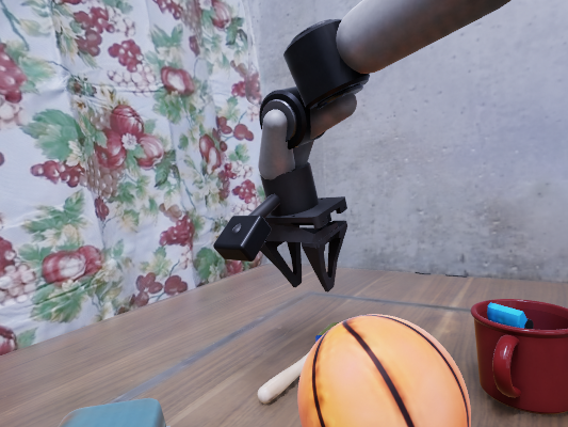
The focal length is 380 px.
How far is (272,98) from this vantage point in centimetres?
37.0

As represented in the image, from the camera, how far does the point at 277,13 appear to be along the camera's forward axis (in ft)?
3.37

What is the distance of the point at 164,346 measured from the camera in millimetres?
540

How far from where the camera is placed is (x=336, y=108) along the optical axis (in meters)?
0.34

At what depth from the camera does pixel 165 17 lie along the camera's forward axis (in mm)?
783

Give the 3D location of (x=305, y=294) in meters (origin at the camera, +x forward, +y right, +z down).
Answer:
(0.757, 0.042, 0.159)

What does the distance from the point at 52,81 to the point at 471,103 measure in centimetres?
76.8

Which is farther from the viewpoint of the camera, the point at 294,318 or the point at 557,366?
the point at 294,318

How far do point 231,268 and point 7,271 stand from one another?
1.673 ft

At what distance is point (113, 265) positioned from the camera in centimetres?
69.3

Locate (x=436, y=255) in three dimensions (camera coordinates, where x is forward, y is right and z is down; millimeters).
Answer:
(851, 337, 93)

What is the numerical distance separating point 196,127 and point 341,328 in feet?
2.31

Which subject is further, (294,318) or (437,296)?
(437,296)

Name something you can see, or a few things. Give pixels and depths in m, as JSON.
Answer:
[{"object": "red cup", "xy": [539, 378], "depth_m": 0.332}]

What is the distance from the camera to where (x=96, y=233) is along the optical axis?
660 mm

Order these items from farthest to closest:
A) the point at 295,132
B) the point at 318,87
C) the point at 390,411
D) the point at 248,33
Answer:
the point at 248,33, the point at 295,132, the point at 318,87, the point at 390,411

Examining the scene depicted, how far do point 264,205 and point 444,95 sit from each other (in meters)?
0.60

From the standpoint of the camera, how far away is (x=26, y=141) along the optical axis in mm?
577
